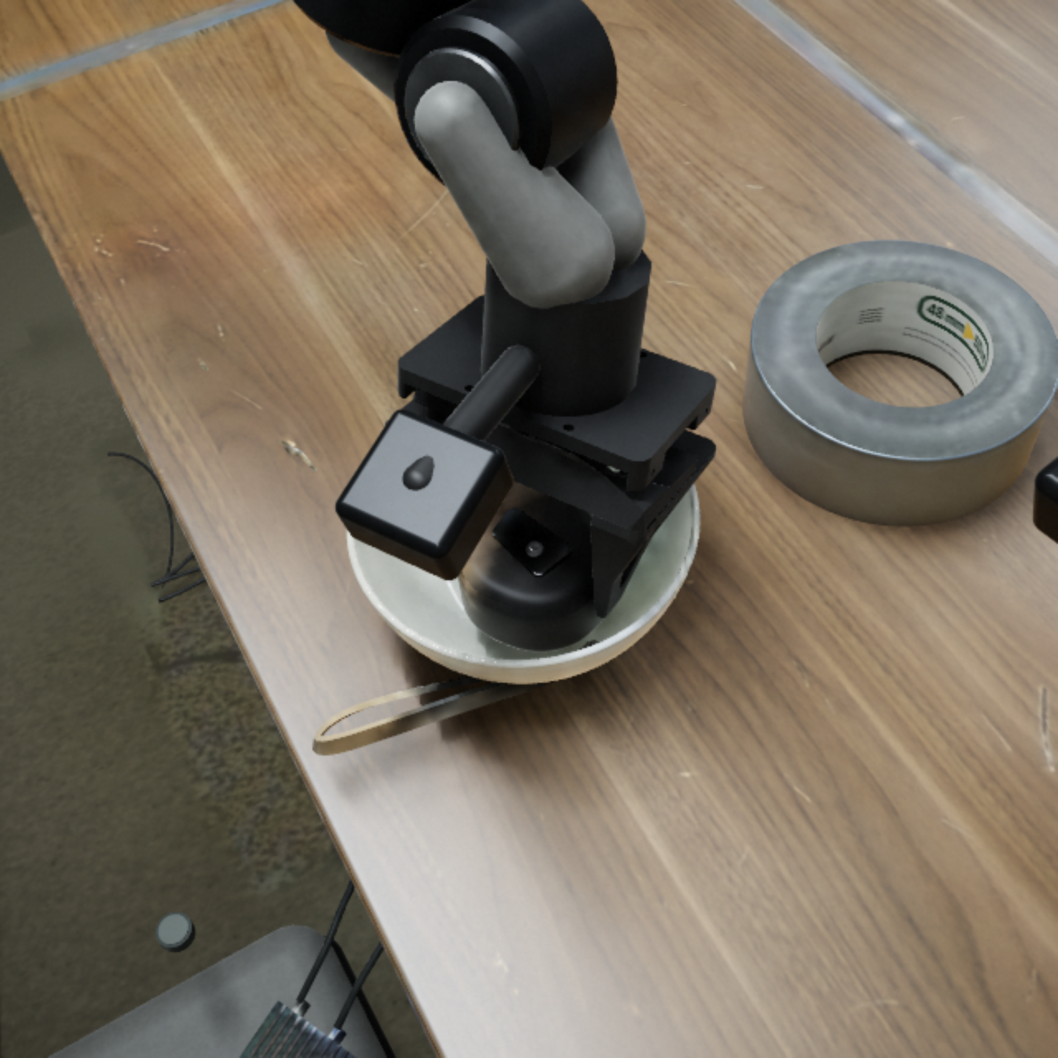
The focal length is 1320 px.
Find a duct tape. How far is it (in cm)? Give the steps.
Location: (926, 290)
Opposite edges: (747, 365), (1051, 402)
Apparent span = sqrt((1051 - 747)^2 + (402 - 365)^2) = 306 px
Physical span ≈ 13.2 cm
Depth = focal length * physical span / apparent span = 1320 * 13.2 / 306 = 56.9 cm
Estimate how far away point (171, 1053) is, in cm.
113.9
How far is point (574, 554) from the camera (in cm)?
52.5
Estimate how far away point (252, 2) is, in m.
0.87
